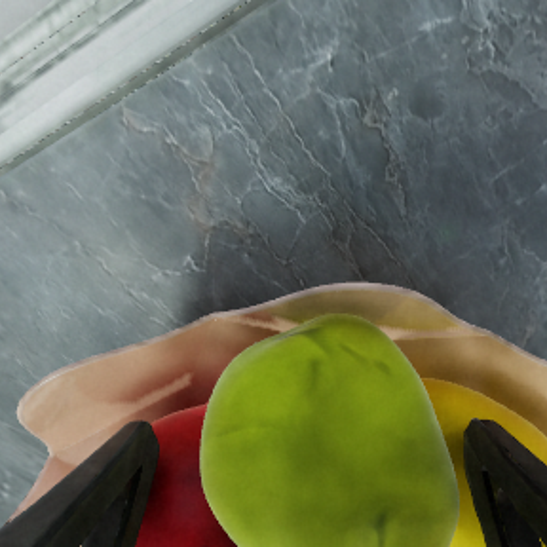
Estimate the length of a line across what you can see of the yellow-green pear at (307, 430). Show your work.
Physical span: about 5.5 cm
Endpoints: (201, 430), (440, 430)
Apparent span = 440 - 201 = 239 px
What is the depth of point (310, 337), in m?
0.081
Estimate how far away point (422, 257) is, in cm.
15.1
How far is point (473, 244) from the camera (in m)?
0.148
